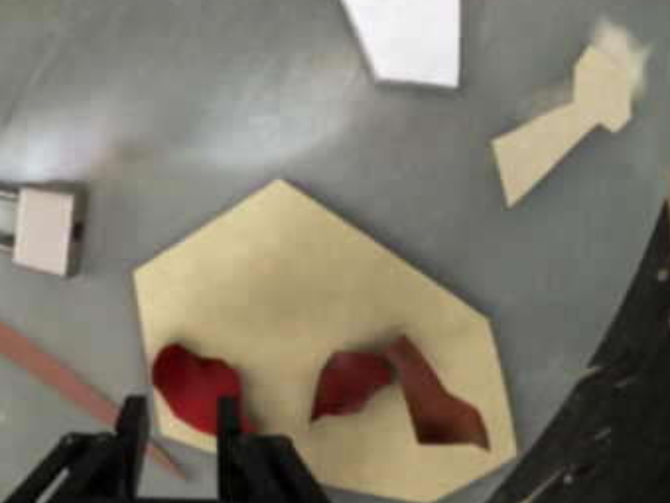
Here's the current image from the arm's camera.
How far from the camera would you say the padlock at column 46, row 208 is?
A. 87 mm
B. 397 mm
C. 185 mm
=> C
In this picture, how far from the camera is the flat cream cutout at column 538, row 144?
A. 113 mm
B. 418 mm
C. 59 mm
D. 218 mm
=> D
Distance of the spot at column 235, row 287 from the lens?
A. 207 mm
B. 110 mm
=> A
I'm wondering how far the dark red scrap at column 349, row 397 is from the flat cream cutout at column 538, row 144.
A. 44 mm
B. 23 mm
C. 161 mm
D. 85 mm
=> C
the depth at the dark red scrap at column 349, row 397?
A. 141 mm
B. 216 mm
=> B
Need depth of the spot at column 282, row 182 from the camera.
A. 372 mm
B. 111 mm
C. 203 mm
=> C
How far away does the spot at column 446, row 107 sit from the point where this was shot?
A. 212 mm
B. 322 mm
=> A
